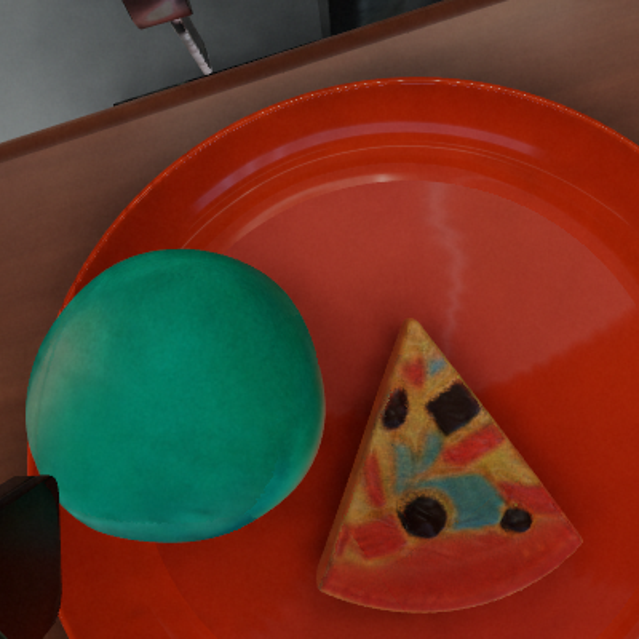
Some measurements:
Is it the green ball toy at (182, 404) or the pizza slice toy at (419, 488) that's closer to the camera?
the green ball toy

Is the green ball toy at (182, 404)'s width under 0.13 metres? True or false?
true

